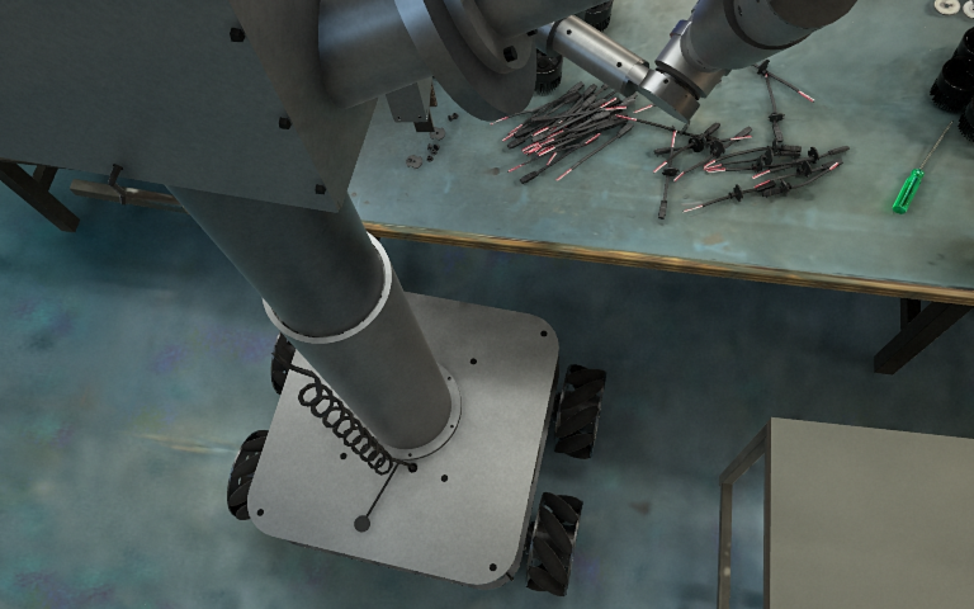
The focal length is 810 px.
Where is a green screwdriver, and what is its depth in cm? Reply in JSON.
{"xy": [907, 198], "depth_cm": 109.0}
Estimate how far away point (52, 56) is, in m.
0.457
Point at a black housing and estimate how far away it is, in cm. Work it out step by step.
Position in the image: (958, 88)
Endpoints: (951, 58), (951, 110)
Size in the image = 110 − 58 = 52 px
True size ≈ 7.3 cm
Depth = focal length × true size / size in the image = 810 × 7.3 / 52 = 113.7 cm
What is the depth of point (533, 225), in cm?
114.3
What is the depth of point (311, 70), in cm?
47.6
